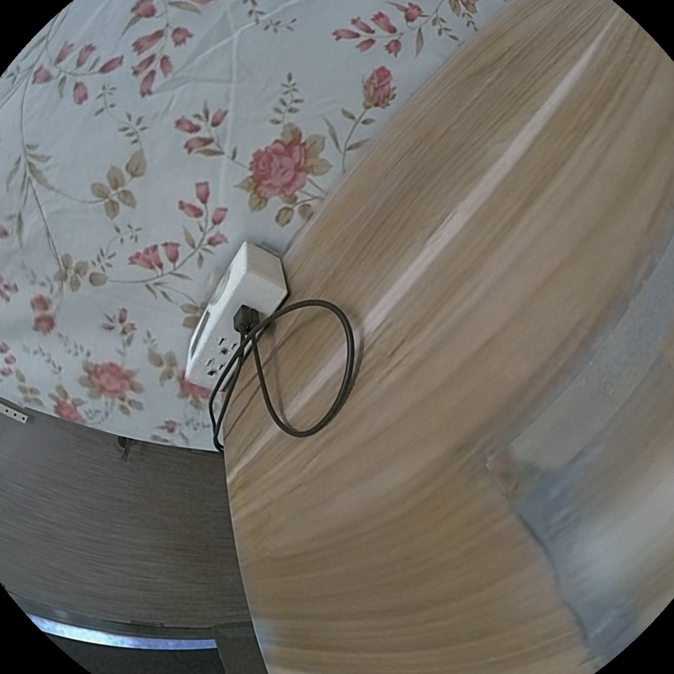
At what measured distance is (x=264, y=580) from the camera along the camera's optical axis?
146mm

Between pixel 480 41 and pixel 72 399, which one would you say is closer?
pixel 480 41

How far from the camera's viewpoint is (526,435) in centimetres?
7.7

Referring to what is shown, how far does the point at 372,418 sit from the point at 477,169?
140 millimetres

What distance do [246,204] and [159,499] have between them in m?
1.400

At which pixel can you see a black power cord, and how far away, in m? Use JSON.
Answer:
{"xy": [265, 322], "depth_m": 0.184}

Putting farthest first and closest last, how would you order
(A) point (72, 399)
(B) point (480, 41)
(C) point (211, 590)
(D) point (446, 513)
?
(C) point (211, 590)
(A) point (72, 399)
(B) point (480, 41)
(D) point (446, 513)

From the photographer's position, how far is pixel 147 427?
35.3 cm

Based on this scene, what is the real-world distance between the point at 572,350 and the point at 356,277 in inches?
5.15

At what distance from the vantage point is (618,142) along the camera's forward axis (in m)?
0.063

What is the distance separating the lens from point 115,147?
0.164 metres

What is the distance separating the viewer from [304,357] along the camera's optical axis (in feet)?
0.641

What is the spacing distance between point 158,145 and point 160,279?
138mm

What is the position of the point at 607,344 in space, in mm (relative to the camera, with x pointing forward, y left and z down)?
(63, -83, 3)

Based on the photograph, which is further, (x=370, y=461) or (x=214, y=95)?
(x=214, y=95)

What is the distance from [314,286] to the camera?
219mm

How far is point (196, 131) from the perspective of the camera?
0.186 meters

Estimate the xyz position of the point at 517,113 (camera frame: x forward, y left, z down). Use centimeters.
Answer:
(11.1, -10.4, -12.9)
